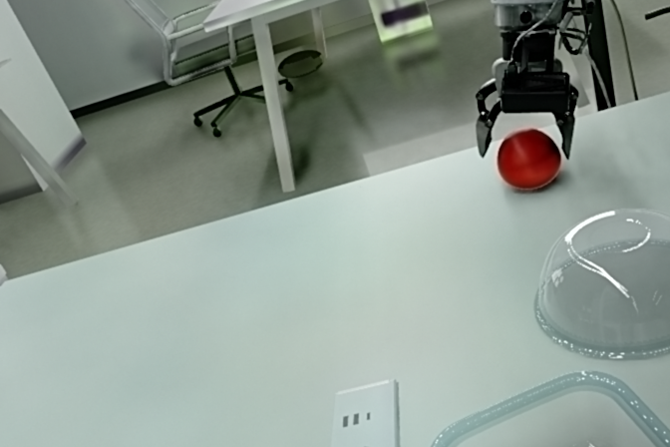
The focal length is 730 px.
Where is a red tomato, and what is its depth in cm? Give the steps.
Position in the image: (540, 155)
Edges: (496, 158), (561, 158)
Apparent size = 561 − 496 = 65 px
Actual size ≈ 7.5 cm
Depth = focal length × actual size ÷ apparent size = 730 × 7.5 ÷ 65 = 84.2 cm
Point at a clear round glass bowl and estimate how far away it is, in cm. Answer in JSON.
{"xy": [596, 299], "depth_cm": 59.2}
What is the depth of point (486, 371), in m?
0.632
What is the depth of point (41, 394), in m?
0.825
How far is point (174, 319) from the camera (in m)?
0.875
